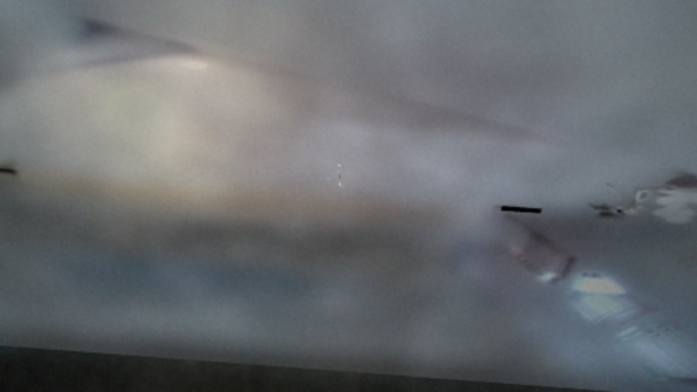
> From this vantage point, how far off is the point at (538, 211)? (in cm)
about 212cm
